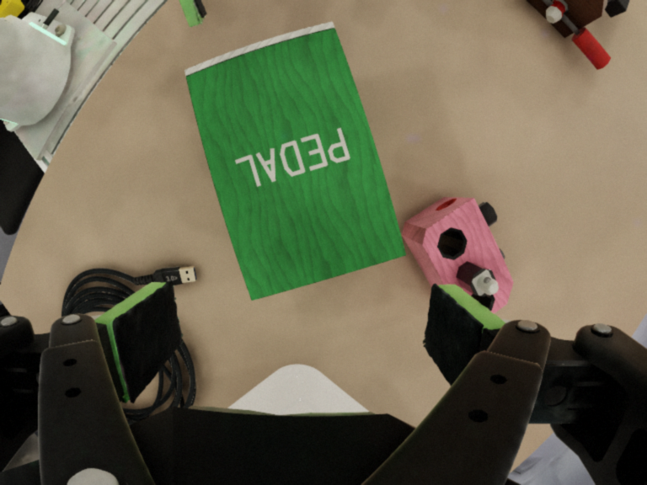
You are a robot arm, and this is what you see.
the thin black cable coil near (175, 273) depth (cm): 24.1
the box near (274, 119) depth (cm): 13.8
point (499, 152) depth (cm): 24.0
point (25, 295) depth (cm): 25.5
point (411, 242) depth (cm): 22.6
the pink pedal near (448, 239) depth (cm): 22.1
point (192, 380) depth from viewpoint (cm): 24.8
